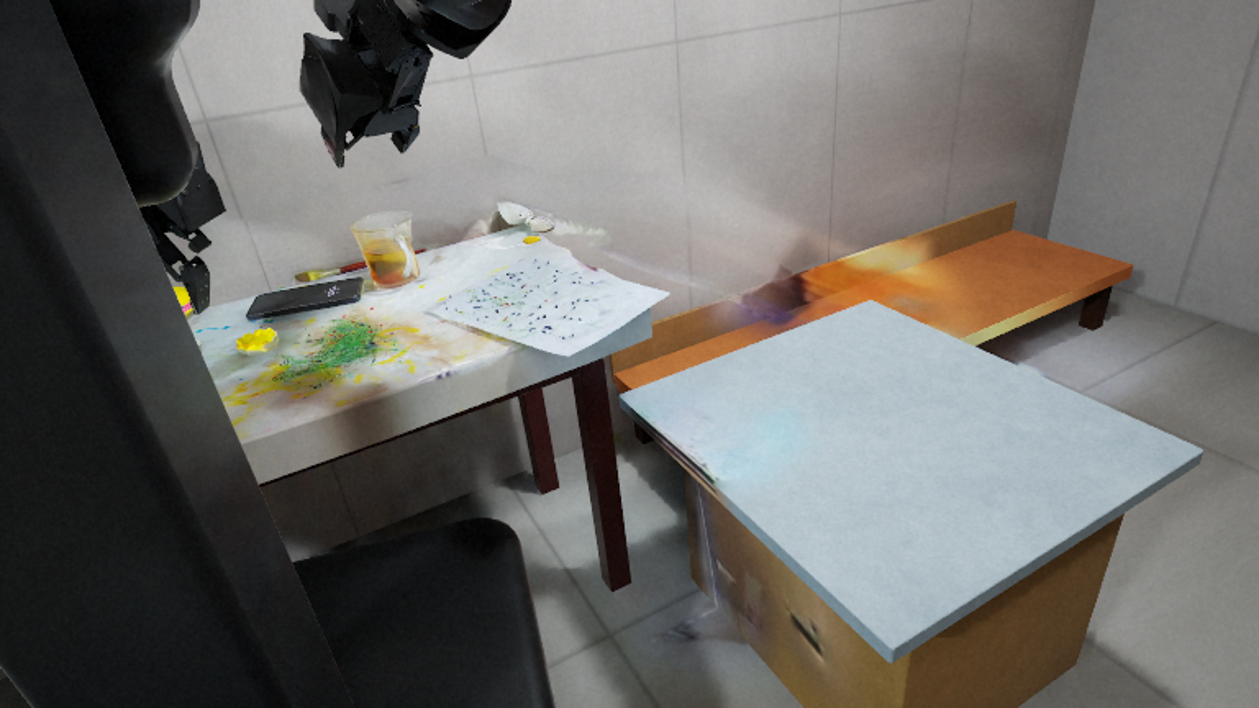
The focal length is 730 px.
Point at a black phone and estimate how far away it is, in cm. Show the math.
Location: (353, 290)
Edge pixels: (249, 308), (361, 289)
Apparent size = √((361 - 249)² + (308 - 289)²) = 114 px
Actual size ≈ 16.6 cm
Distance from the camera = focal length · actual size / apparent size = 730 · 16.6 / 114 = 106.3 cm
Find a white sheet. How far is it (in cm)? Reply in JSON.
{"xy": [497, 302], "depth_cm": 104.1}
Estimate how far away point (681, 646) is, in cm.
114.3
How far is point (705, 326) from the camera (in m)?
1.635
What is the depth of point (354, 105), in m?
0.810
